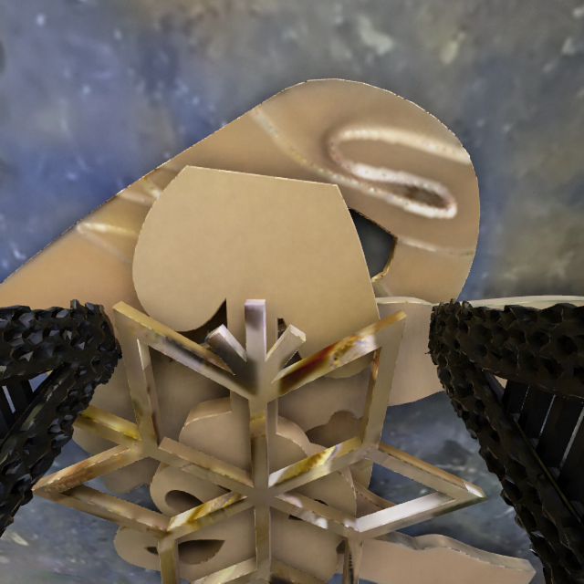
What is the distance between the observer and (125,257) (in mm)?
92

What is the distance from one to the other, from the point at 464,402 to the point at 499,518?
0.13 meters

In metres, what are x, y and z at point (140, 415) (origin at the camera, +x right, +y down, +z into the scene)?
(-0.048, 0.039, 0.088)

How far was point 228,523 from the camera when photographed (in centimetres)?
11.0

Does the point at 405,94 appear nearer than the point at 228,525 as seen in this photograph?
Yes

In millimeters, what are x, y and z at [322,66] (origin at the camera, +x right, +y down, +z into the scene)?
(9, -65, 80)

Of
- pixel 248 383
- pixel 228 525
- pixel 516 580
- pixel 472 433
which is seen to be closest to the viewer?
pixel 472 433

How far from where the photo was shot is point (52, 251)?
92 millimetres

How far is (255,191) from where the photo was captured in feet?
0.24

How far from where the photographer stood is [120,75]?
0.08 meters

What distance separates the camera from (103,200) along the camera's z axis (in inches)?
3.57

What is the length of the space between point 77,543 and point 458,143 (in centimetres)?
24.0

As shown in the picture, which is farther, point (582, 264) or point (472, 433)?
point (582, 264)

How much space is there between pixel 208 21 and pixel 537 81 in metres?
0.10

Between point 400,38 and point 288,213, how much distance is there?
0.194 feet

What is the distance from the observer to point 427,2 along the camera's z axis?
0.249 feet

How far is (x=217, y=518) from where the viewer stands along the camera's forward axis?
0.336ft
